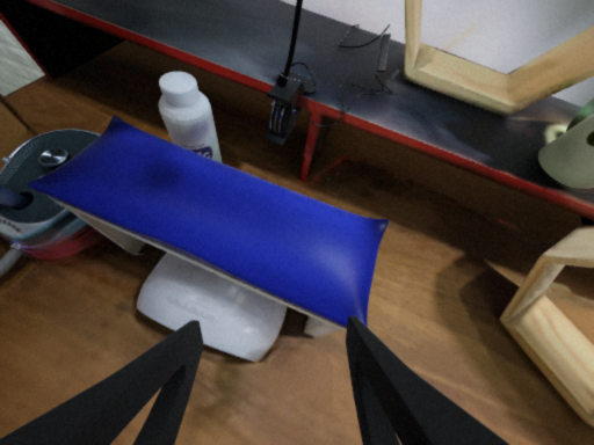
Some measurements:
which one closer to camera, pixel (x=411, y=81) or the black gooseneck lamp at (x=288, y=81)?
the black gooseneck lamp at (x=288, y=81)
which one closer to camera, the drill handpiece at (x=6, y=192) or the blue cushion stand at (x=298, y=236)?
the blue cushion stand
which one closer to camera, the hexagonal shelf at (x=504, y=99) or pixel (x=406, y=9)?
pixel (x=406, y=9)
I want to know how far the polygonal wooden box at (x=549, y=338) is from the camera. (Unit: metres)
0.336 m
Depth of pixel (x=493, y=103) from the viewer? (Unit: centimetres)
33.2 cm
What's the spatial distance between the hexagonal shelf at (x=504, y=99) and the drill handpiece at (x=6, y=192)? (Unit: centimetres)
63.7 cm
